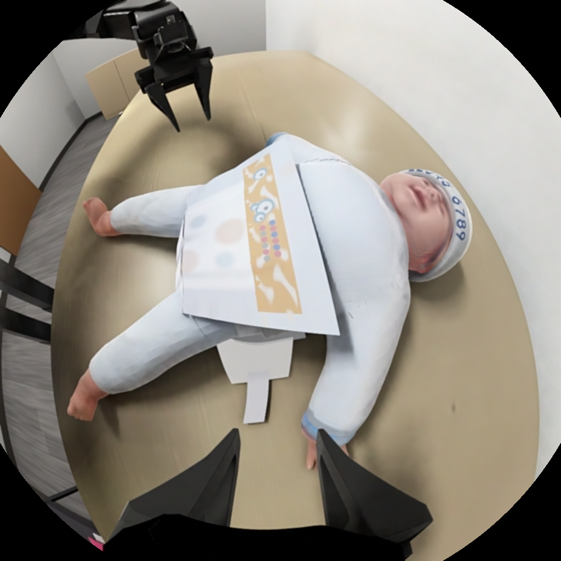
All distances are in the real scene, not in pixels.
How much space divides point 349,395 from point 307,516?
18.1cm

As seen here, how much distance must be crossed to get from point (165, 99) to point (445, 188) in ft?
1.074

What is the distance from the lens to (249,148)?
1.117 feet

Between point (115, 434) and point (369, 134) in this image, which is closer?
point (115, 434)

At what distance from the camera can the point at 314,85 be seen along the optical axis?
477 millimetres

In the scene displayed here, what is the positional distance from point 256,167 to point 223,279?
0.110 meters

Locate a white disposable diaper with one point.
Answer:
[272, 280]

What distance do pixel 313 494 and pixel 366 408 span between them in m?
0.136

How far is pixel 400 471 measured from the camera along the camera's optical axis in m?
0.167

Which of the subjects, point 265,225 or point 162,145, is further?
point 162,145

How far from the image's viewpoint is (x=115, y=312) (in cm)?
23.3

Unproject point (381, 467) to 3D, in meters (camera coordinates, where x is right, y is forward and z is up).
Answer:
(0.115, 0.173, -0.212)

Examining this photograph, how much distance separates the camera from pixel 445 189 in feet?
0.537

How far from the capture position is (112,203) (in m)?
0.300

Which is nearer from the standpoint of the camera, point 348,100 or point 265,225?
point 265,225

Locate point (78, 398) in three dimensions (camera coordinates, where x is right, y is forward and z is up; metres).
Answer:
(-0.222, 0.149, -0.130)

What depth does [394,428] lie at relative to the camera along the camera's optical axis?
190mm

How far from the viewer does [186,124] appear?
1.263 feet
